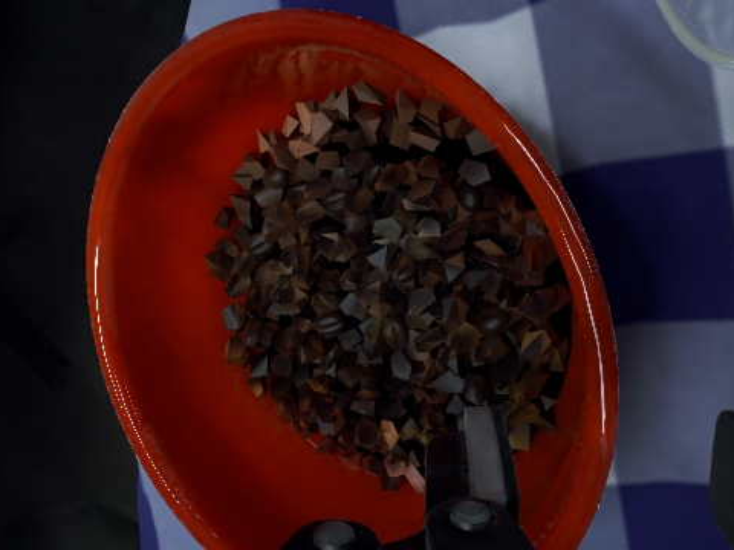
Operator: Compare the depth of pixel 136,77 and the coffee bean near 493,318; which is closer to the camera?
Robot: coffee bean near 493,318
Operator: Can you tell how far the small dark brown chunks near 373,420 is from the camera in inches?
Robot: 10.5
Operator: Is pixel 31,280 nearer to the point the photo was taken from than pixel 292,378?
Robot: no
Operator: From this vantage point, how far off is pixel 560,136 in inches?
Robot: 9.2
Operator: What distance separates the small dark brown chunks near 373,420 from pixel 318,482 in inches?
Robot: 1.2
Operator: Say how far the coffee bean near 493,318 is from pixel 136,179. Answer in inches.
Robot: 4.3
